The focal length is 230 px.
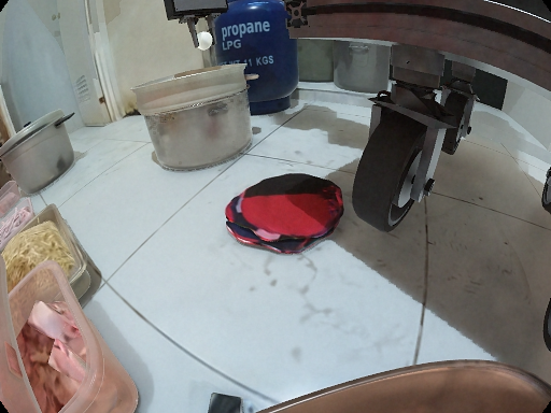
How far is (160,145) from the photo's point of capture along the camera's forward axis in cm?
46.2

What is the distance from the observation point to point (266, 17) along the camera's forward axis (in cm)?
53.7

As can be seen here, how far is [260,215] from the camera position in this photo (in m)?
0.33

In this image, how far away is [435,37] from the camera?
0.09m

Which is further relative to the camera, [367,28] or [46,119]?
[46,119]

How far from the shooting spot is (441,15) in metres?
0.08

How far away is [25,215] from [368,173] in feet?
2.42

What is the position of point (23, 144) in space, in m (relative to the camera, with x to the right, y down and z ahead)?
(-0.831, -0.204, 0.416)

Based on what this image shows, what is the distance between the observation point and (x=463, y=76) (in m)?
0.32

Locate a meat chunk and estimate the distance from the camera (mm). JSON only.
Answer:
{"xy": [41, 317], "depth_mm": 134}

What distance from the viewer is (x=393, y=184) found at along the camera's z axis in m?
0.20

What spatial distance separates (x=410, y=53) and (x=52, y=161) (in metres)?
0.99

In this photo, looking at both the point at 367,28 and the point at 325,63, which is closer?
the point at 367,28

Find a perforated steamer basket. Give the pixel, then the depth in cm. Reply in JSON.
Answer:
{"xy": [229, 77], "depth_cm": 41.6}

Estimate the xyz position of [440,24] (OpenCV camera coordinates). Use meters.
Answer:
(0.097, -0.107, 0.081)

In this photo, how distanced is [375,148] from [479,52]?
5.51 inches

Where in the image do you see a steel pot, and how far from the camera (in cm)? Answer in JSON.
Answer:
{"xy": [180, 151], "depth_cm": 45.8}

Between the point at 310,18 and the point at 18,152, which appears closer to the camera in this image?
the point at 310,18

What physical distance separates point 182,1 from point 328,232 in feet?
1.89

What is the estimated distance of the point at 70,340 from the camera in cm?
14.2
